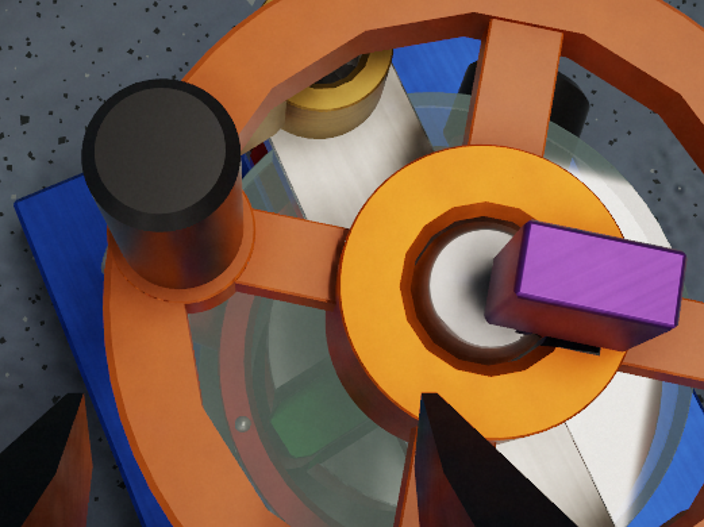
Tell me whether the jaws would still fall short of the spot at (68, 287) once pushed 5.4 cm along their axis. (Y/N)
Y
Give the along-axis distance from the fingertip plane to the key. I need it in cm. A rough figure will do. Leave out the unit.
2
From the fingertips, how far forward (along the gripper axis) is the spot at (511, 414) (cm)? A rough figure will do. Leave out the unit.
2
Horizontal alignment with the key requires moving which way, left or right?
right
The spot at (511, 414) - right of the hand or not? (Y/N)
Y
sideways offset the spot at (68, 287) vs gripper
I need it in cm. A rough figure will do. Leave out the unit. Use signs: + is right.
-4
